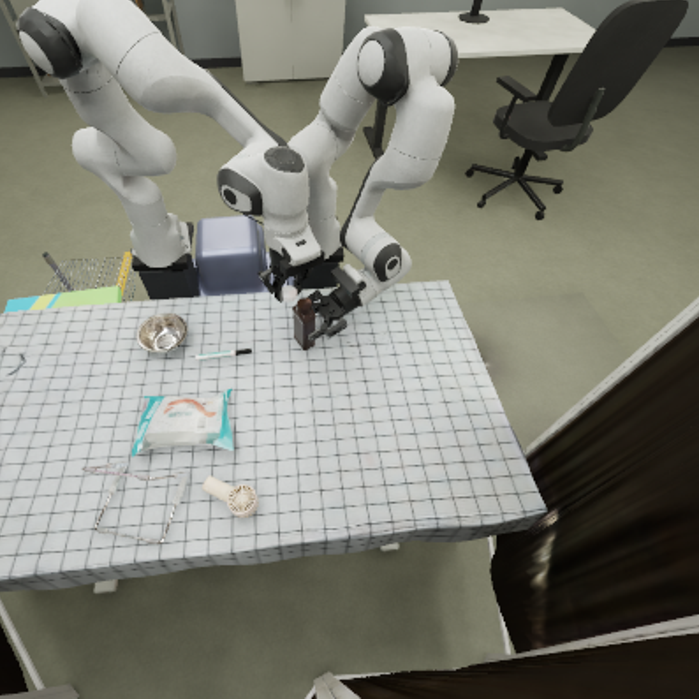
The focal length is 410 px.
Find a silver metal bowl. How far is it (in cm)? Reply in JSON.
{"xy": [157, 335], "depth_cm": 113.6}
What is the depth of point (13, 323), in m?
1.163
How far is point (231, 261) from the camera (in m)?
1.327
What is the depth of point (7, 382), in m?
1.048
